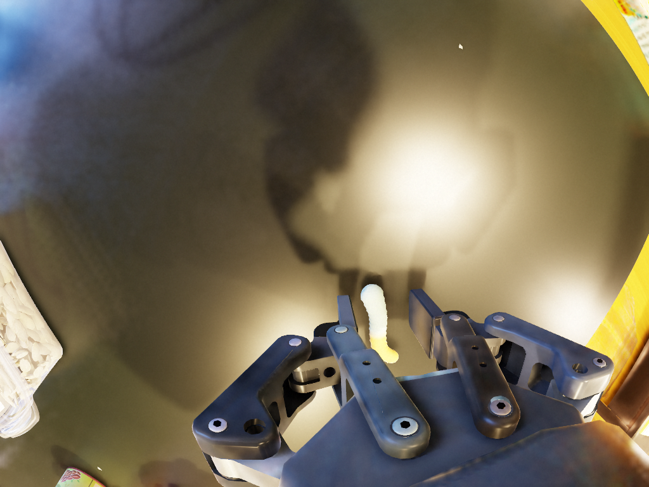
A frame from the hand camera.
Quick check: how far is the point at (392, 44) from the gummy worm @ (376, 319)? About 151 mm, straight-line.
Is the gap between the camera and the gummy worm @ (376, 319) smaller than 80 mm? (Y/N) N.
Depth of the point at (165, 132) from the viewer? About 149 mm.
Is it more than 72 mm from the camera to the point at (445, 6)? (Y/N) Y.
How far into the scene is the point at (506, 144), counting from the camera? 154 mm from the camera.
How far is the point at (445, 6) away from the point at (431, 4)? I get 9 mm.
